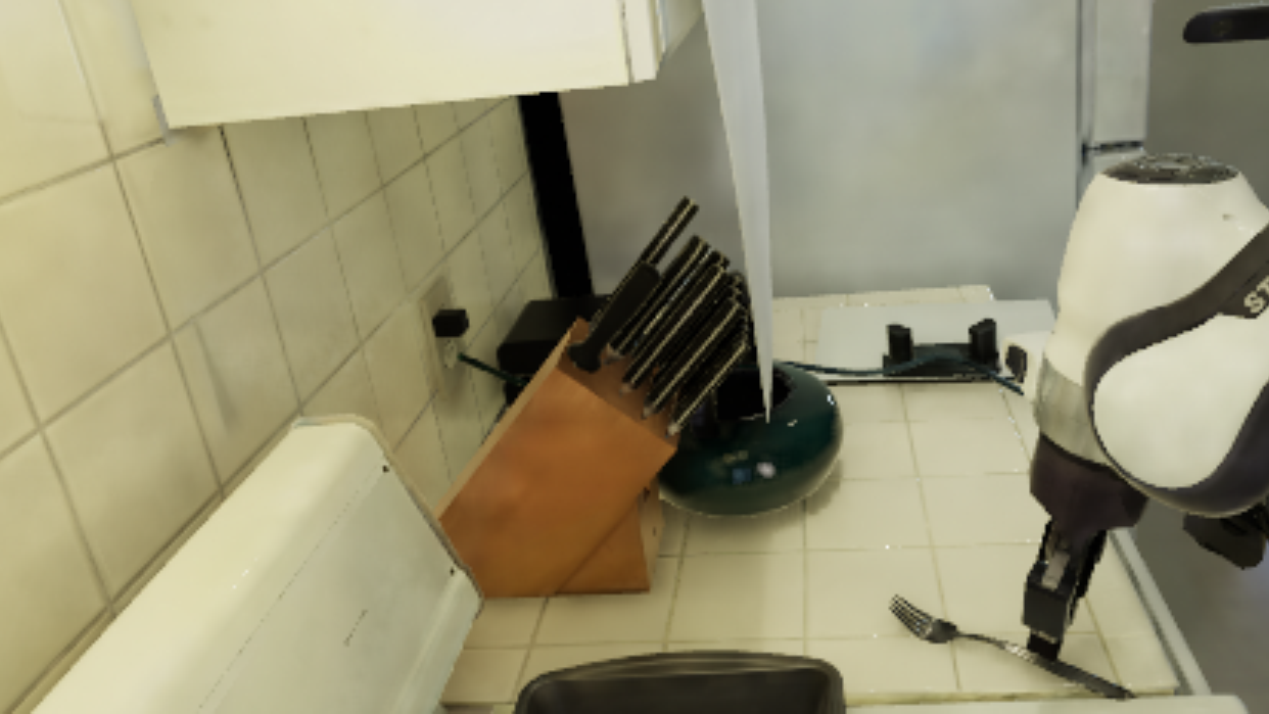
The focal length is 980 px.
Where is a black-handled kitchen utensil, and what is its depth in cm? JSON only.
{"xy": [614, 320], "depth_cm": 77.2}
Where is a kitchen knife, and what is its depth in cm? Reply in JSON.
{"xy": [654, 353], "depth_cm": 78.6}
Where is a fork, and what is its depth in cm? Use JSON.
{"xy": [1065, 669], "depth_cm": 70.5}
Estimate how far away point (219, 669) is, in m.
0.466
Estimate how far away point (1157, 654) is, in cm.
71.4
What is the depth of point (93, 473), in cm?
52.7
